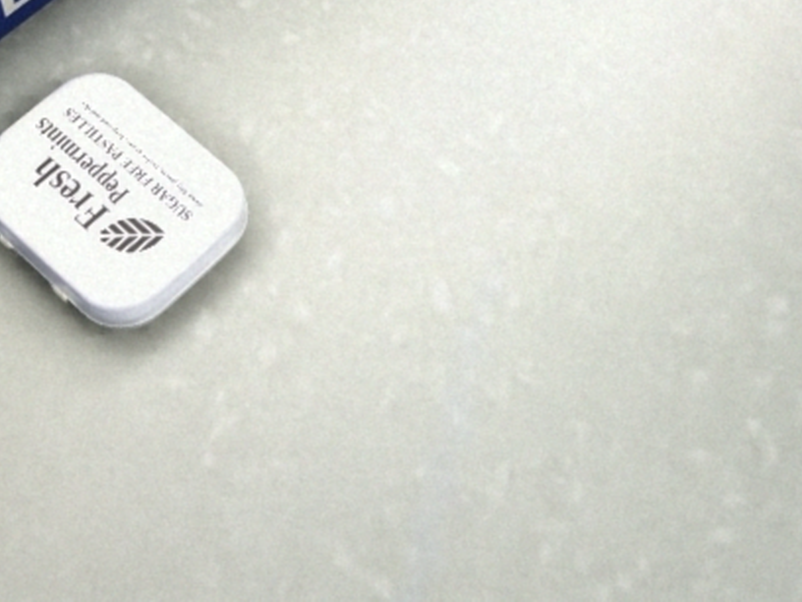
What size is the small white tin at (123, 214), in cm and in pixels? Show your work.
Real span ≈ 6.0 cm
Endpoints: (25, 116), (194, 284)
Apparent span = √((194 − 25)² + (284 − 116)²) = 238 px
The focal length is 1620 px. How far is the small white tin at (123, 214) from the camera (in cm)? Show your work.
Depth = focal length × real span / apparent span = 1620 × 6.0 / 238 = 40.8 cm
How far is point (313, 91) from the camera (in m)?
0.419
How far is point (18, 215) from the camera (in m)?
0.383
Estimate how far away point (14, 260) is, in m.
0.393
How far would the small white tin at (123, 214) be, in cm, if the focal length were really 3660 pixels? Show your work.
Depth = focal length × real span / apparent span = 3660 × 6.0 / 238 = 92.3 cm
